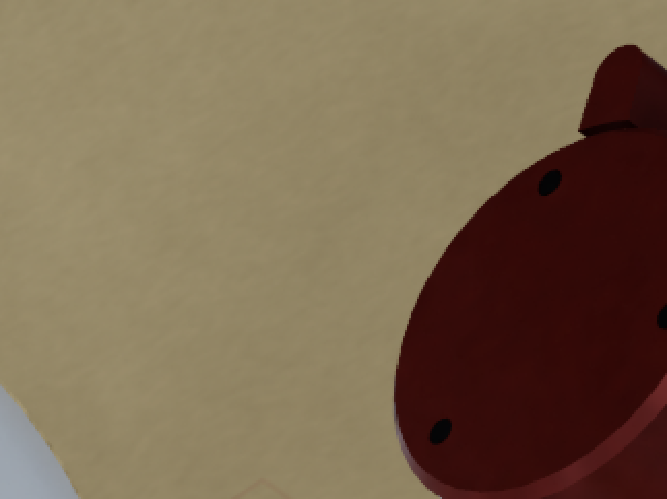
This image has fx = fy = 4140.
**Question:** How far is the spot at pixel column 162, row 429 from me, looking through this camera, in meters? Roughly is fine. Return JSON.
**Answer:** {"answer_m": 0.77}

**Question:** What's the depth of the spot at pixel column 265, row 431 in this frame, in meters? Roughly is fine. Return JSON.
**Answer:** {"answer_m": 0.77}

**Question:** Please report the distance between the lens and the spot at pixel column 513, row 91. Give it in meters. Roughly is fine. Return JSON.
**Answer:** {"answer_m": 0.81}

**Question:** Please report the distance between the lens and the spot at pixel column 335, row 283. Give it in meters. Roughly is fine. Return JSON.
**Answer:** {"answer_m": 0.79}

**Question:** What's the depth to the spot at pixel column 418, row 7, in meters? Roughly is fine. Return JSON.
**Answer:** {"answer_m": 0.82}

**Question:** Find the distance between the spot at pixel column 263, row 289 and the camera. Give it in meters. Roughly is fine. Return JSON.
**Answer:** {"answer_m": 0.79}

